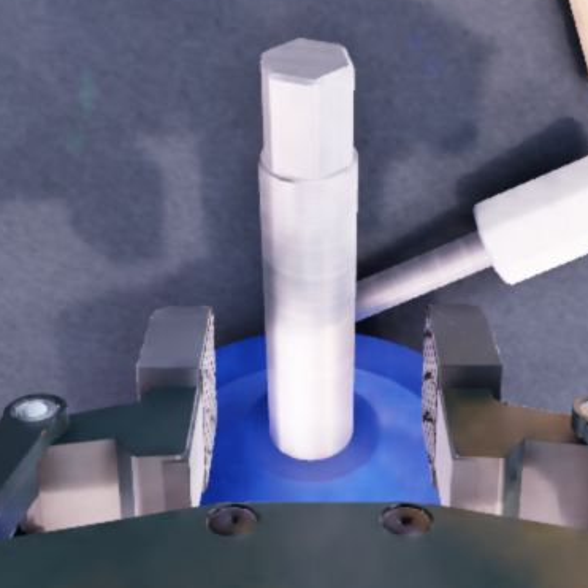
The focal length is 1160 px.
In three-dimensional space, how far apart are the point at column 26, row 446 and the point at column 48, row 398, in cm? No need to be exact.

Approx. 1 centimeter.

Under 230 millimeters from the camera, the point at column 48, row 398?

Yes.

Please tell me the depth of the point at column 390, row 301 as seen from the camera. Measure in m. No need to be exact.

Approx. 0.19 meters.

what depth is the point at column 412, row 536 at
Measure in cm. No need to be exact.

Approx. 11 centimeters.

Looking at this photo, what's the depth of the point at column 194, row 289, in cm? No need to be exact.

Approx. 19 centimeters.

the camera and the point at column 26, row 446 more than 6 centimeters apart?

Yes.

